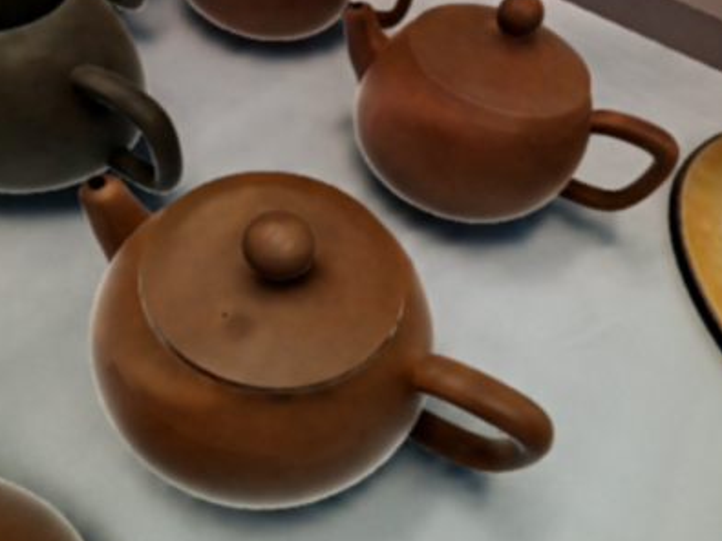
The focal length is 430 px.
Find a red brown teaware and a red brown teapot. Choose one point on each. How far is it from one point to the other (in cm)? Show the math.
Red brown teaware: at (501, 53), depth ≈ 12.4 cm
Red brown teapot: at (408, 139), depth ≈ 13.1 cm
Difference across the image ≈ 3.3 cm
Depth difference = 13.1 - 12.4 = 0.7 cm
Distance = √(difference across the image² + depth difference²) = √(3.3² + 0.7²) = 3.4 cm
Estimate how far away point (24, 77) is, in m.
0.109
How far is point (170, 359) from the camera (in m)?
0.075
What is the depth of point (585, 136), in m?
0.134
